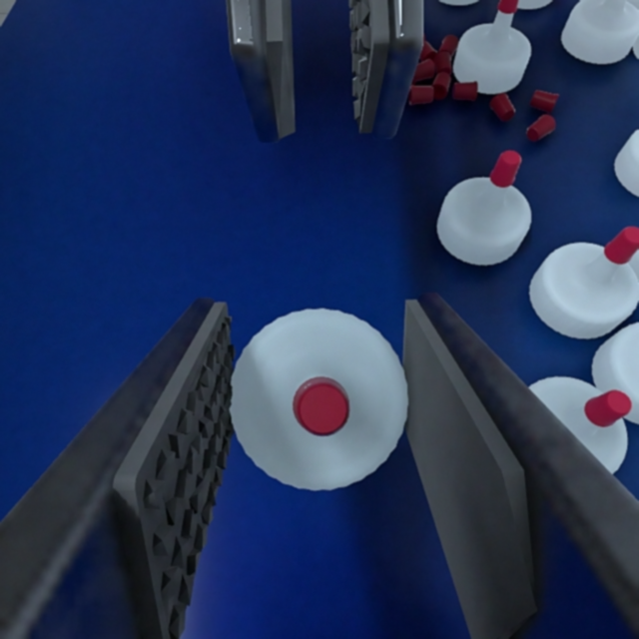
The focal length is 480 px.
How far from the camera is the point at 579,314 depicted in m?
0.16

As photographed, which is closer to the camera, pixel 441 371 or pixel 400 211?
pixel 441 371

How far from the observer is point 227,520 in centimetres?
14.9

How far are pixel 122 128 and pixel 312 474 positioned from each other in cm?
20.4

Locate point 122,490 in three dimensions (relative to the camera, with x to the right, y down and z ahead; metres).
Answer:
(-0.018, 0.015, 0.043)

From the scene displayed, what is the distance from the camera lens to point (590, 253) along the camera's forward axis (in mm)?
171

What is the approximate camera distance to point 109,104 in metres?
0.23

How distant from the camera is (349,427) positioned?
0.08m

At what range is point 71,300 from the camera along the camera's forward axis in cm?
18.5

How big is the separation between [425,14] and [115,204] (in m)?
0.19

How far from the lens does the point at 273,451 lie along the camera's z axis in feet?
0.28

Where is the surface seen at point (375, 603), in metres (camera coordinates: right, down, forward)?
(0.016, 0.082, 0.139)

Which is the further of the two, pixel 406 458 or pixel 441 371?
pixel 406 458

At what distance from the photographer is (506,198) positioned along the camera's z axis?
0.598 ft

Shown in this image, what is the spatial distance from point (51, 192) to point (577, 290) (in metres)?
0.21

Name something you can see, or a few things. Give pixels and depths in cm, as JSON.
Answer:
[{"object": "finished cap", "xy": [607, 295], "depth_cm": 16.3}]

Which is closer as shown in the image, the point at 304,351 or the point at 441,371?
the point at 441,371

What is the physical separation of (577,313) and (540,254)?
0.117 feet
